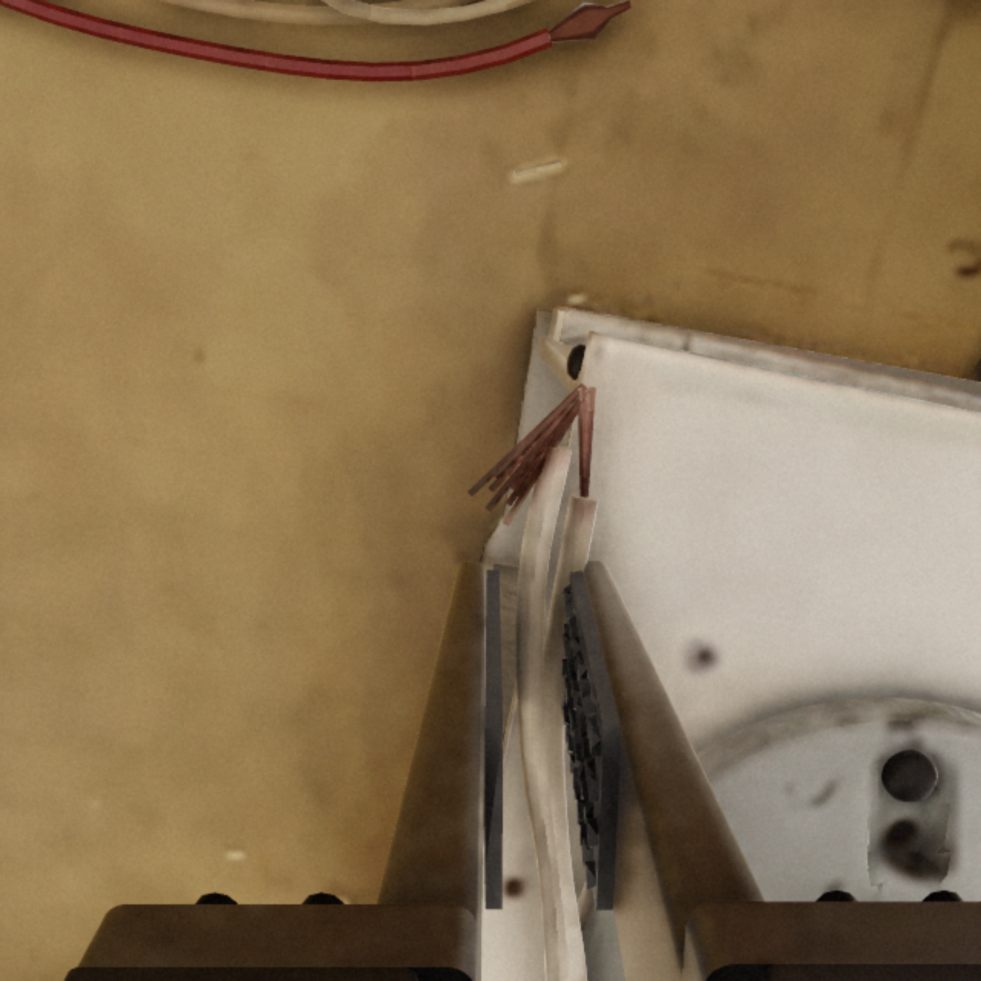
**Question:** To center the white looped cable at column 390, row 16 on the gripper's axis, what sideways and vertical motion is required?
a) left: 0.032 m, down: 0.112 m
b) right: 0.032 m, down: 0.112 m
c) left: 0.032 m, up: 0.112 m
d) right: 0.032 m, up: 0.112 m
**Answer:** c

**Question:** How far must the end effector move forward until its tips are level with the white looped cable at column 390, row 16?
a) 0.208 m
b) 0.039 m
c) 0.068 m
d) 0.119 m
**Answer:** d

